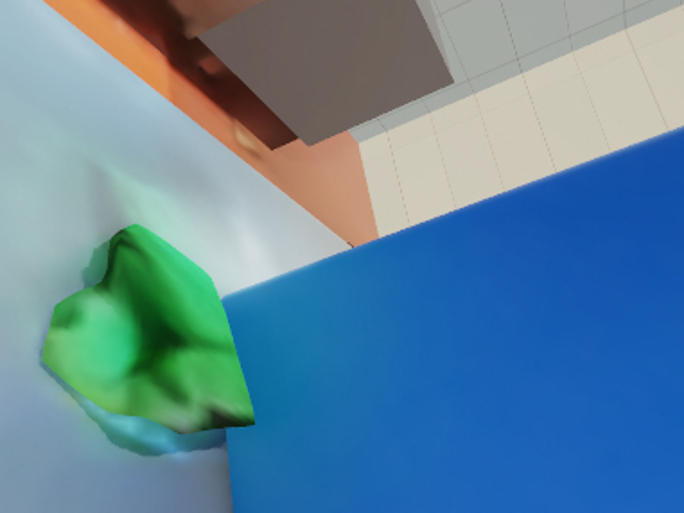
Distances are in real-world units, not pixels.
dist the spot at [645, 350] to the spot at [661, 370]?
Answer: Just about 0.011 meters.
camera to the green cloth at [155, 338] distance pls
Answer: It's 0.315 meters away.
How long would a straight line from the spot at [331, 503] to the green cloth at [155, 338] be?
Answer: Looks like 0.129 meters.
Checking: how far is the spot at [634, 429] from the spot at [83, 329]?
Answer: Roughly 0.259 meters.
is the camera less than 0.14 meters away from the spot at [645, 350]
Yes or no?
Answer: no
